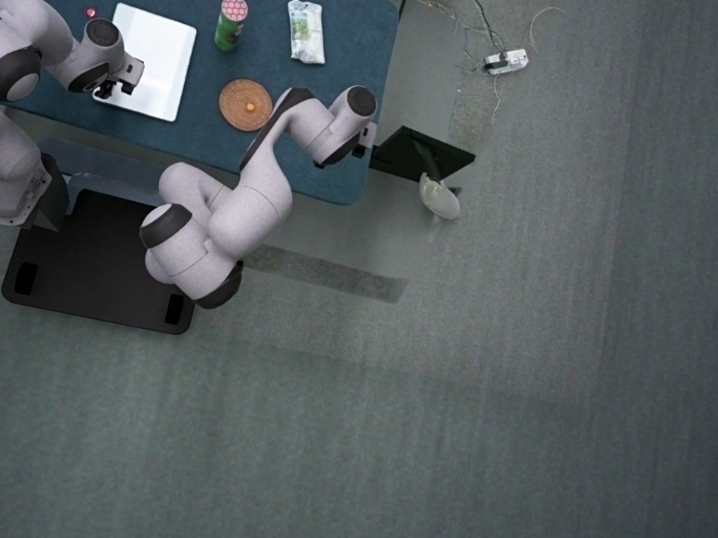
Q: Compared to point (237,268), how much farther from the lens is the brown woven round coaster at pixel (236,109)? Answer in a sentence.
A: Depth difference is 0.68 m.
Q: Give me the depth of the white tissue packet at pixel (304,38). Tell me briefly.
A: Maybe 1.93 m.
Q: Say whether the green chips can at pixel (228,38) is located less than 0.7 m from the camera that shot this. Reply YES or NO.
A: NO
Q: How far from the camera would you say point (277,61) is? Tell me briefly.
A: 1.93 m or so.
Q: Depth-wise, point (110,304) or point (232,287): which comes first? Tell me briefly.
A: Point (232,287), by the look of it.
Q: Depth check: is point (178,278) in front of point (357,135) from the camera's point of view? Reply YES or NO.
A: YES
